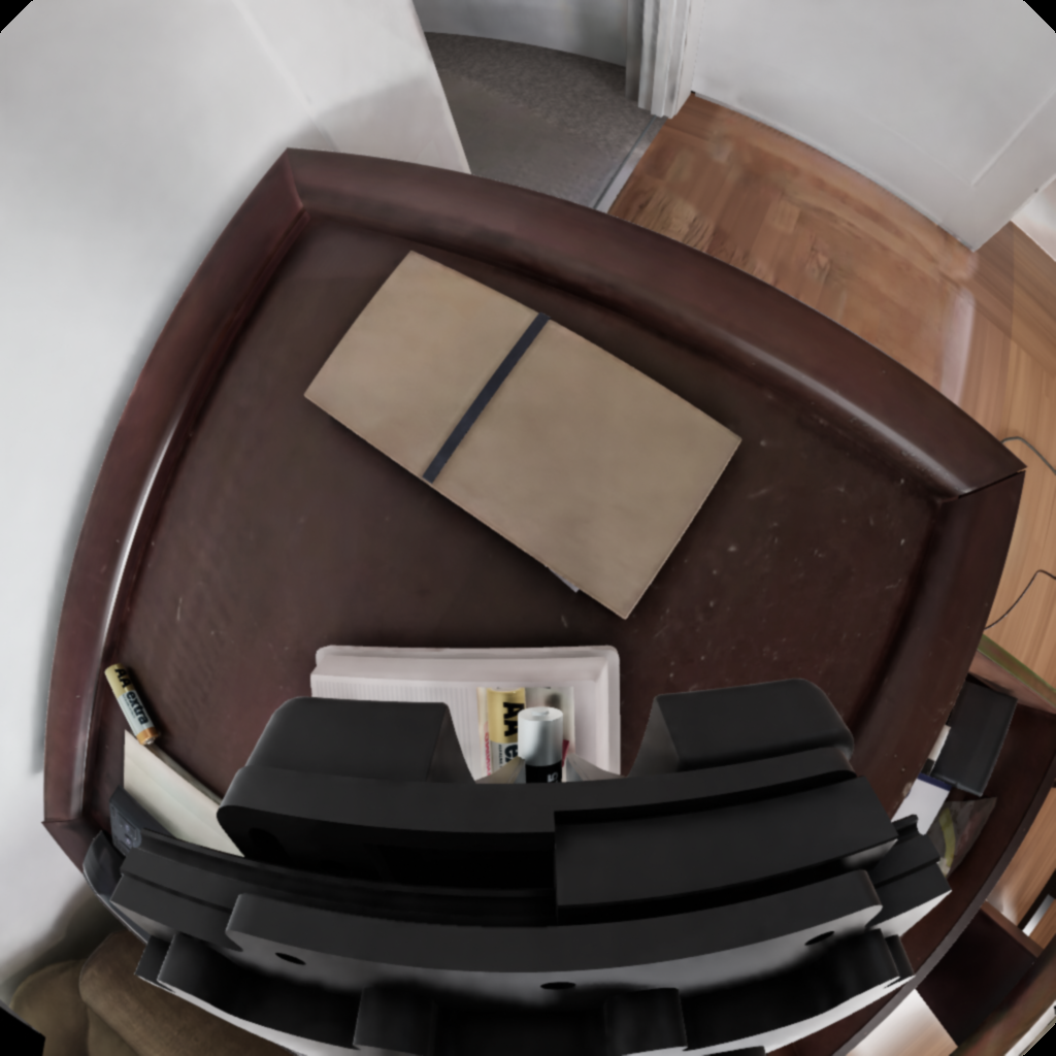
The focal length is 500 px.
Input: the brown notebook located at 409,380 how wide
A rough figure will do.
Output: 8 centimetres.
Input: The brown notebook located at 409,380 and the black container located at 963,753: which one is nearer to the camera?
Output: The brown notebook.
Input: Say how far the black container located at 963,753 is from the battery located at 149,731. A rough figure will do.
Output: 54 centimetres.
